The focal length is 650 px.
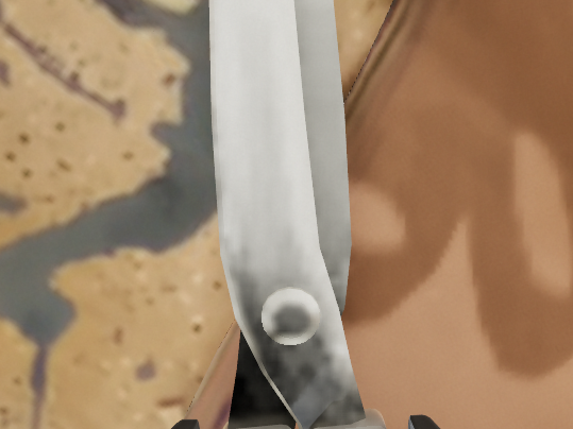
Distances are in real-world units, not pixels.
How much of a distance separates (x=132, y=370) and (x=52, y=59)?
0.252ft

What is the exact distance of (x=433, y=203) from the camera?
15.2 centimetres

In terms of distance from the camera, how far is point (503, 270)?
0.505 ft

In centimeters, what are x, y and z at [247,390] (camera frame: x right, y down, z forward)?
(-0.6, 2.8, 10.4)

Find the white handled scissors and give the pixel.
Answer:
(259, 240)

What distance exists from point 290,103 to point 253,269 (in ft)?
0.083

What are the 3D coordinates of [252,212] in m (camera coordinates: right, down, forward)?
(-0.005, 0.000, 0.097)

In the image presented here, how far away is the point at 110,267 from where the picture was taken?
0.525 ft

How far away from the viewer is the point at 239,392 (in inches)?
4.09

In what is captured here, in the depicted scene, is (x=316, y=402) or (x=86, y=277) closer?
(x=316, y=402)

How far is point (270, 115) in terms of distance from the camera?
95 mm

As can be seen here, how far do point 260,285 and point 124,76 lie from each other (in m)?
0.075

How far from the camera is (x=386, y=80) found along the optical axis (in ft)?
0.483

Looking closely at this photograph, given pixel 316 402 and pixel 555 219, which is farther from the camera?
pixel 555 219

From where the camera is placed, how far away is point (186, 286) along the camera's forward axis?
0.525 feet

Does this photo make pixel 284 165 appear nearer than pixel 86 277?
Yes

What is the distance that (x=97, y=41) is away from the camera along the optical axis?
0.150 metres
